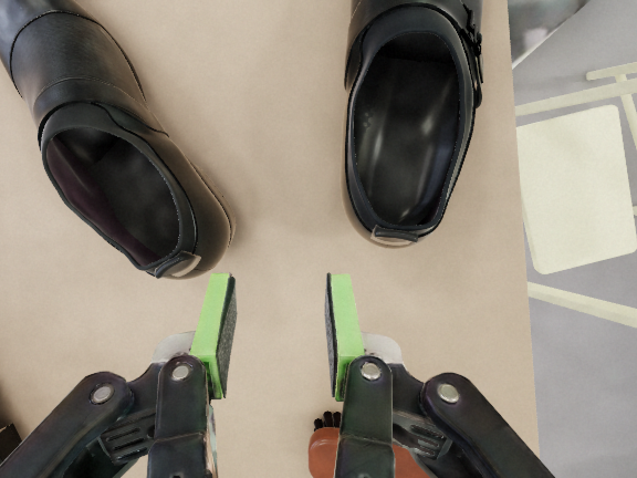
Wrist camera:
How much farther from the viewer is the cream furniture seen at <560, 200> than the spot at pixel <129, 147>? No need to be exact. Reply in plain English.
By about 55cm.
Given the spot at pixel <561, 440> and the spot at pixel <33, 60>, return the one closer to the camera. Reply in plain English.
The spot at pixel <33, 60>, by the look of it.
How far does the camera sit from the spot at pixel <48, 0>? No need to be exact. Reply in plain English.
I'd estimate 25cm.
